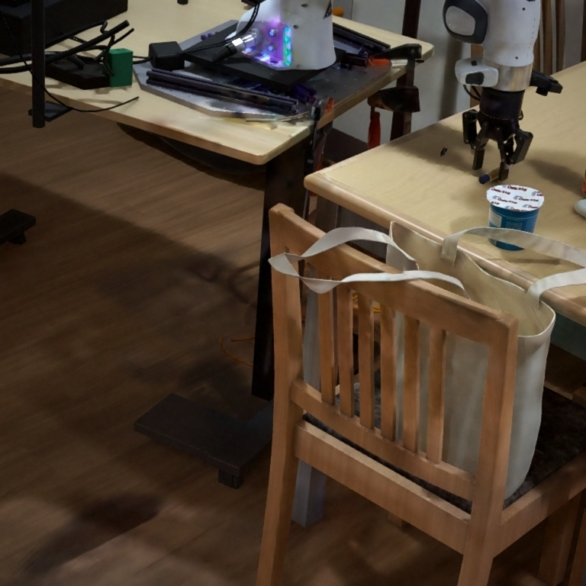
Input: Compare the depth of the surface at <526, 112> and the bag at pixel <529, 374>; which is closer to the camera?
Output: bag at pixel <529, 374>
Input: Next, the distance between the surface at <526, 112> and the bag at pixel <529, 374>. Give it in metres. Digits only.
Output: 0.9
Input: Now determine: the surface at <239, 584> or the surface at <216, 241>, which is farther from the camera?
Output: surface at <216, 241>
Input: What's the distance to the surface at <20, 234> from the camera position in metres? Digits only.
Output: 4.2
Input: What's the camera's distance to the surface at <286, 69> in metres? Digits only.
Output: 3.2
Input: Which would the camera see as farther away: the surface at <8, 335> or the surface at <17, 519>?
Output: surface at <8, 335>
